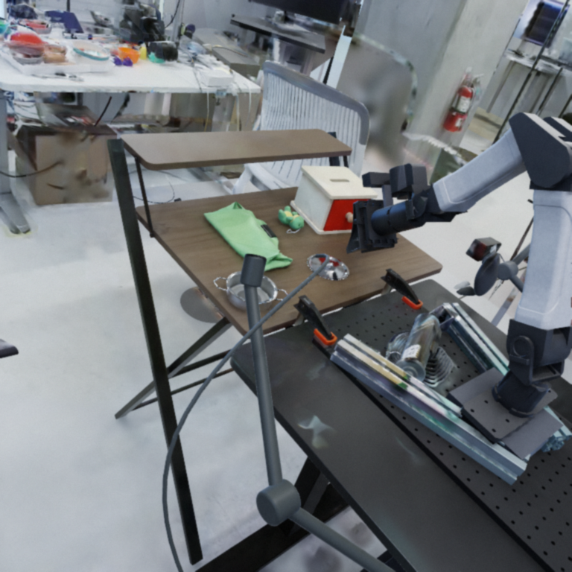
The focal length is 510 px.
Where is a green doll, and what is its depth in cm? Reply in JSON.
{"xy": [292, 220], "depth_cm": 122.7}
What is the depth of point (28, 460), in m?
1.344
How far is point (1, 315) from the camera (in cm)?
171.4
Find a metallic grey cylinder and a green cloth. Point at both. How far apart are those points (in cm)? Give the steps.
Metallic grey cylinder: at (429, 334), depth ≈ 92.5 cm
Green cloth: at (244, 232), depth ≈ 113.6 cm
Gap in the image plane ≈ 40.8 cm
Depth gap = 113.6 - 92.5 = 21.1 cm
Straight-line distance = √(gap in the image plane² + depth gap²) = √(40.8² + 21.1²) = 45.9 cm
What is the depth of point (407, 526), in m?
0.669
